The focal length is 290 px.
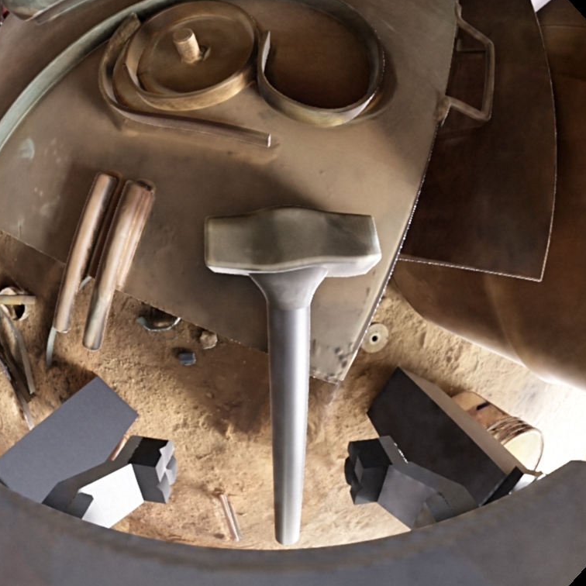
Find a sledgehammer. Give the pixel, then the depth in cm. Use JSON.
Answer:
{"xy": [280, 251], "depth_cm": 14.9}

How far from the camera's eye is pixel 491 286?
0.963 ft

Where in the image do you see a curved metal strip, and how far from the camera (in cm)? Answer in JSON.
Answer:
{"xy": [80, 46], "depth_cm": 13.2}

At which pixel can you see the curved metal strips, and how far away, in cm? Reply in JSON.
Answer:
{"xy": [3, 354], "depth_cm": 48.6}

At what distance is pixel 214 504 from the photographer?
0.666 meters

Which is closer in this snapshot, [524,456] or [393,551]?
[393,551]

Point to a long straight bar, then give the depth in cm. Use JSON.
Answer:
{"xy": [5, 298], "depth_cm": 43.4}

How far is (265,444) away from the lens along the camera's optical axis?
0.641 metres

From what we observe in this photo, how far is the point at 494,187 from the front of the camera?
8.23 inches

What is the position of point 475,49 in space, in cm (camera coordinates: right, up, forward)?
(24.7, 30.9, 23.0)

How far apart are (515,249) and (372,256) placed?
0.131 meters

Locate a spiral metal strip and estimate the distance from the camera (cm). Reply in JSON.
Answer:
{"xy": [187, 103], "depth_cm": 15.8}

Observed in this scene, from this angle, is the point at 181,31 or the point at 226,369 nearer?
the point at 181,31

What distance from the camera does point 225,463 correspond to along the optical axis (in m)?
0.641

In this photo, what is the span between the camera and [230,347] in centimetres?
59.0

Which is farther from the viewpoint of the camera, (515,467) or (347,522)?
(347,522)

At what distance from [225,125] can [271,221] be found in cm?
7.2

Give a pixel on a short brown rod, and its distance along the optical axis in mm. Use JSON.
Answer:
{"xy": [65, 315], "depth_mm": 169}

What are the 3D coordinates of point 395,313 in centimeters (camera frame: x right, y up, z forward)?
(22.7, -4.5, 61.6)

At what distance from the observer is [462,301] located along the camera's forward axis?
37.9cm

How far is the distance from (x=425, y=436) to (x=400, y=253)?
328mm

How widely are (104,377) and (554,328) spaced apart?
827 millimetres

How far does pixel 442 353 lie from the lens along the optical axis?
2.147 feet
